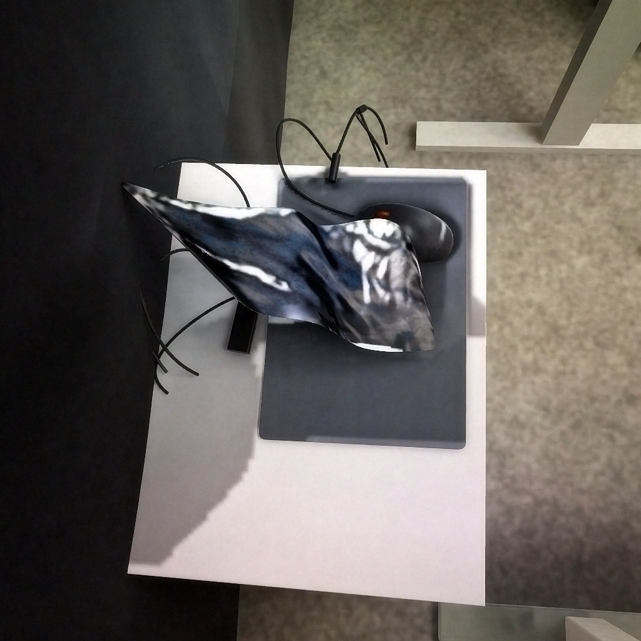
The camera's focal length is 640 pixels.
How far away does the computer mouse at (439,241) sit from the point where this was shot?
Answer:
71.6 centimeters
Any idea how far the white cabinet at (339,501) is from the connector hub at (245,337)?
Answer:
20.8 centimeters
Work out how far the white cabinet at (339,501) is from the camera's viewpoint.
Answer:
68.4 centimeters
